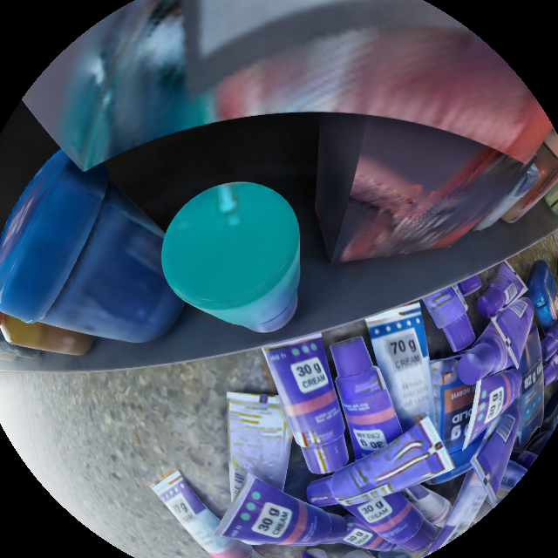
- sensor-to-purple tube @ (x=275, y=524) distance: 0.068m
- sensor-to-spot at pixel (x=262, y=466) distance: 0.103m
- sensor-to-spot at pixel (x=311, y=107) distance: 0.025m
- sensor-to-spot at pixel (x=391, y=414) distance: 0.100m
